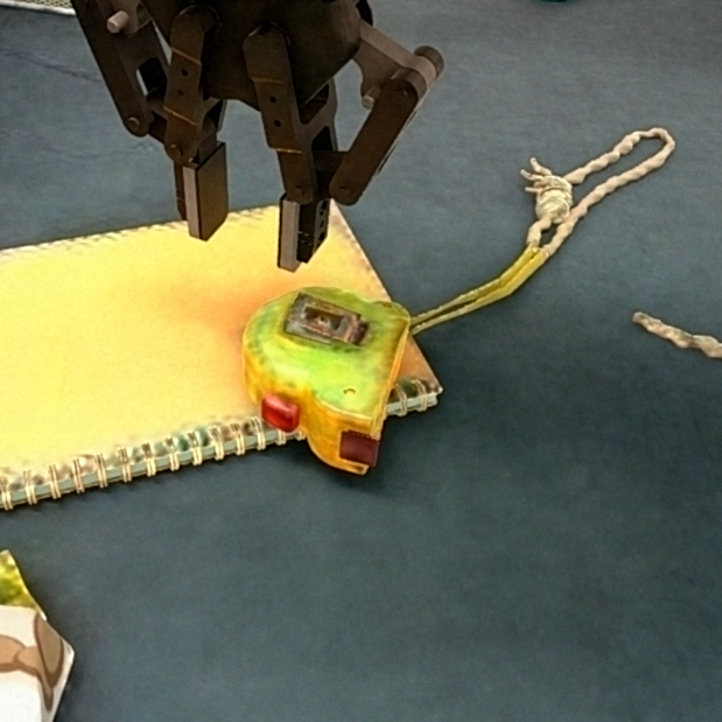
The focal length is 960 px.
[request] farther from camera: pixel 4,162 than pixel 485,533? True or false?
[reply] true
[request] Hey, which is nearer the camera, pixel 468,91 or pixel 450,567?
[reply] pixel 450,567
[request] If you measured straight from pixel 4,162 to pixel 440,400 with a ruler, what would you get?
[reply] 0.283 m
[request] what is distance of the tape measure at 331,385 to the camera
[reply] 0.376 m
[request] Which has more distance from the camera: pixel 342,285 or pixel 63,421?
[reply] pixel 342,285
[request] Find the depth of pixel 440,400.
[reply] 0.436 m
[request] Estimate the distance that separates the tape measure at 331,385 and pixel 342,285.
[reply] 0.103 m
